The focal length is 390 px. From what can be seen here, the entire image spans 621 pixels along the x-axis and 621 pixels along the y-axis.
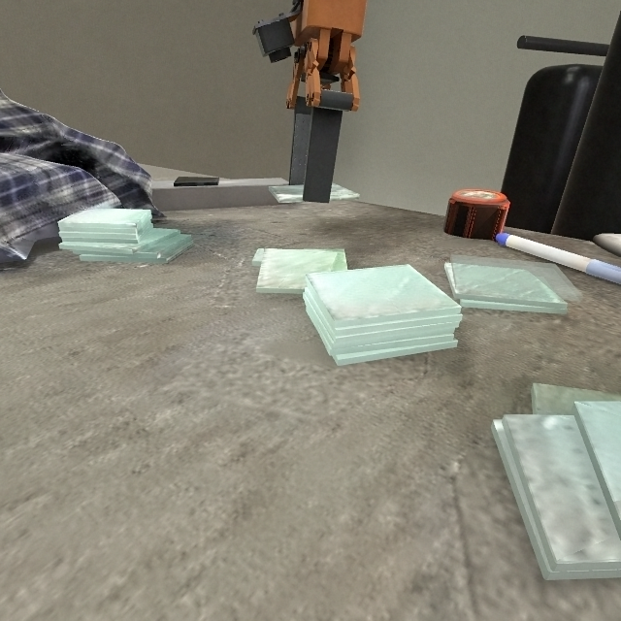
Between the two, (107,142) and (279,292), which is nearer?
(279,292)

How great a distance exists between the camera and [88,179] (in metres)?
0.344

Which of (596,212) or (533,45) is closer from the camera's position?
(596,212)

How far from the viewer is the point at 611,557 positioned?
10.3 cm

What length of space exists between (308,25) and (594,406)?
279 mm

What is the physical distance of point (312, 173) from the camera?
1.001 feet

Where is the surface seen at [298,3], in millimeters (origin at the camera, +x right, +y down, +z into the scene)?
(-9, -216, 278)

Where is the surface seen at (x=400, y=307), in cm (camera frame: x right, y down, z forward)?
(4.6, -0.2, 20.2)

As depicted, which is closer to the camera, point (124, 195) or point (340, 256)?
point (340, 256)

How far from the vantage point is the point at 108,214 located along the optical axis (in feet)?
1.095

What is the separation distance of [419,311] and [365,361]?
0.121ft

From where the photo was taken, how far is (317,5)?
0.259 m

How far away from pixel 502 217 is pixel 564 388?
242 mm

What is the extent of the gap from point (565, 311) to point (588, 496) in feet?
0.537

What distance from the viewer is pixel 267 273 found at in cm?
27.9

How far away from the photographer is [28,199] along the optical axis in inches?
12.33

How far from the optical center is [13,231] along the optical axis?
31.4 cm
